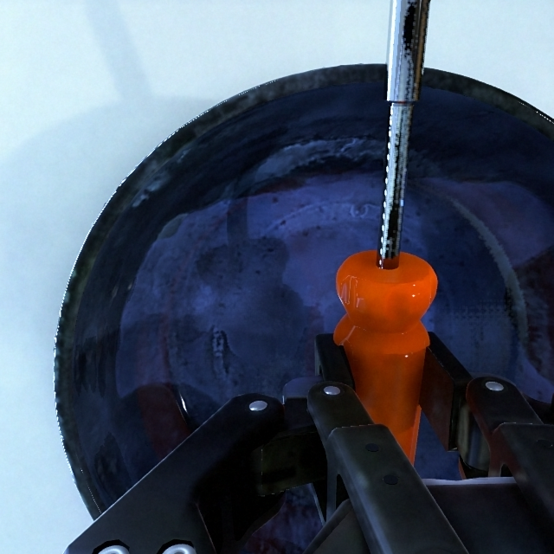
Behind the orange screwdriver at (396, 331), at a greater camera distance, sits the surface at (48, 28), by 2.1 in.
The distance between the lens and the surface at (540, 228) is 6.9 in.
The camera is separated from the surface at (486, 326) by 7.8 in.
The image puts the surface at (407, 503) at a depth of 3.0 in.
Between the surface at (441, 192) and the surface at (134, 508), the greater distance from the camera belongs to the surface at (441, 192).
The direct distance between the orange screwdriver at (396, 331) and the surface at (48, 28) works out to 7.0 in.
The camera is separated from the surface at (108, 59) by 7.8 in.
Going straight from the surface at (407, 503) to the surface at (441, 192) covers 5.3 in.
